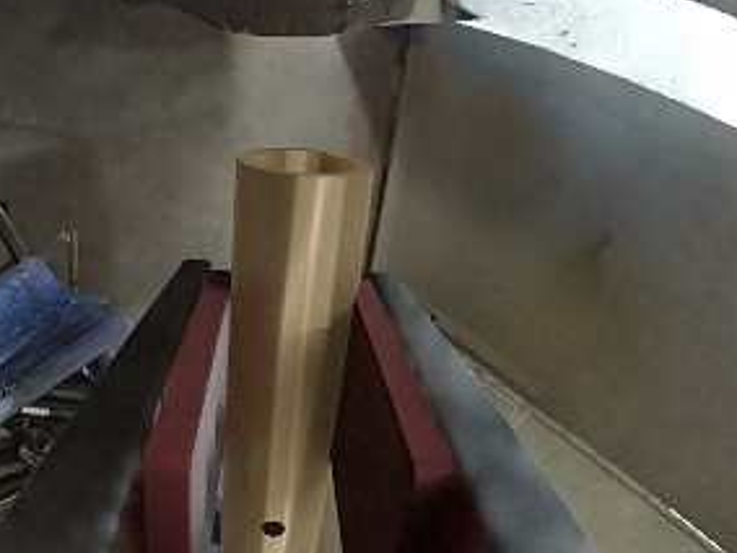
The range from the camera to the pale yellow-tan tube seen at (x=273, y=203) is 5.8 cm.
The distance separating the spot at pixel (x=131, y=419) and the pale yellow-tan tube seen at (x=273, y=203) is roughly 2.9 cm.
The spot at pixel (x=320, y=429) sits 7.1 cm from the camera.
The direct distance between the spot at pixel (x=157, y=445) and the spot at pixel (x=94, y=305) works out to 32.9 cm.
